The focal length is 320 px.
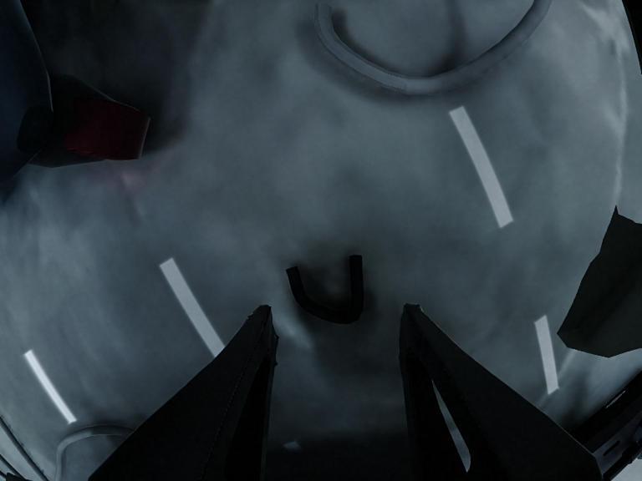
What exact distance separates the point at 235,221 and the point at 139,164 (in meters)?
0.049

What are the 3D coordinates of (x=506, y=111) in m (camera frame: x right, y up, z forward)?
(0.077, 0.054, 0.110)

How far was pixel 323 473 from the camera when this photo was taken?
138 millimetres

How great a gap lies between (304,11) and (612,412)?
28.3 cm

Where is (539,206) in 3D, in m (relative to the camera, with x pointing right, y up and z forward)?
(0.094, 0.015, 0.115)

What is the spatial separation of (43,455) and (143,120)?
0.285 meters

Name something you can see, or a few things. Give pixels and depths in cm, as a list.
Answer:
- black curved tube (357, 271): 11.5 cm
- grey curved cord (452, 81): 9.0 cm

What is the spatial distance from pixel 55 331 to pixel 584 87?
30.3 cm

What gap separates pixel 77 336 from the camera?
12.8 cm

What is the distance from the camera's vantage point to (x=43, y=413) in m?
0.140

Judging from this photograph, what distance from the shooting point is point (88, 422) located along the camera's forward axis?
138mm

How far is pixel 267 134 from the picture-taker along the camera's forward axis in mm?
113

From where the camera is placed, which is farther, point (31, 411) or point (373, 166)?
point (31, 411)

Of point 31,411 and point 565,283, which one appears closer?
point 565,283

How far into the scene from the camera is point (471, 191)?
11.5 cm

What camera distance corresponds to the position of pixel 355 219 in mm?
117

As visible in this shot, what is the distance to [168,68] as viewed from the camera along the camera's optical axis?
0.357 ft
